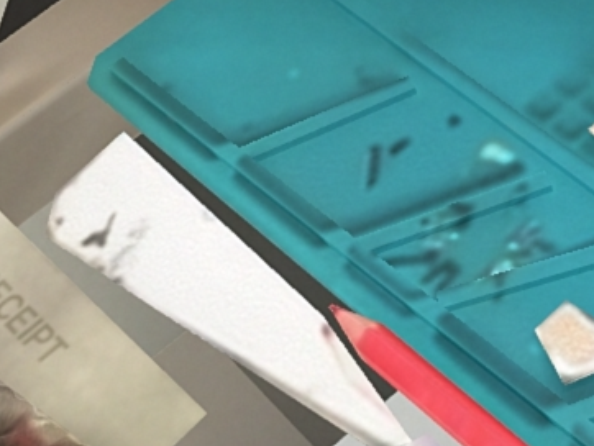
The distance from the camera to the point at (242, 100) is 345mm.
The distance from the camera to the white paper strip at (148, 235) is 329mm.
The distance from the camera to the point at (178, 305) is 316mm.
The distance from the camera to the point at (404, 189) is 319mm.
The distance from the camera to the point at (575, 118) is 319mm.
